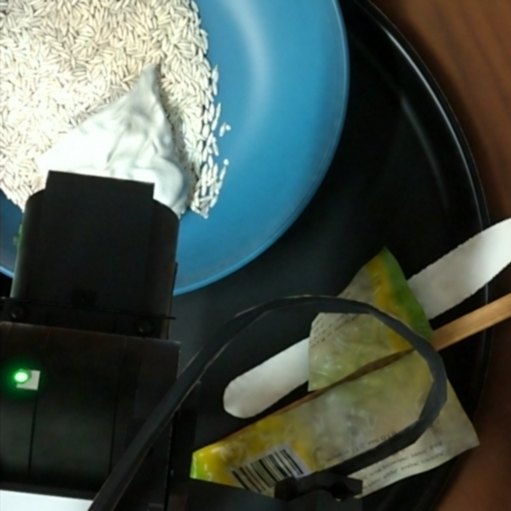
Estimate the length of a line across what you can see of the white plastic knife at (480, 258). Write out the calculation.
Physical size ≈ 2.1 cm
Endpoints: (468, 239), (493, 277)
Apparent size = √((493 − 468)² + (277 − 239)²) = 45 px
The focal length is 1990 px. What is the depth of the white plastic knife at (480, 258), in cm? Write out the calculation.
Depth = focal length × physical size ÷ apparent size = 1990 × 2.1 ÷ 45 = 92.9 cm
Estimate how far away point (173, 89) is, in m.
0.908
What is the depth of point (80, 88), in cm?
89.8
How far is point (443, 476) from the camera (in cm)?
90.4
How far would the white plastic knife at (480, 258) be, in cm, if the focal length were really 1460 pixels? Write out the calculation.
Depth = focal length × physical size ÷ apparent size = 1460 × 2.1 ÷ 45 = 68.1 cm
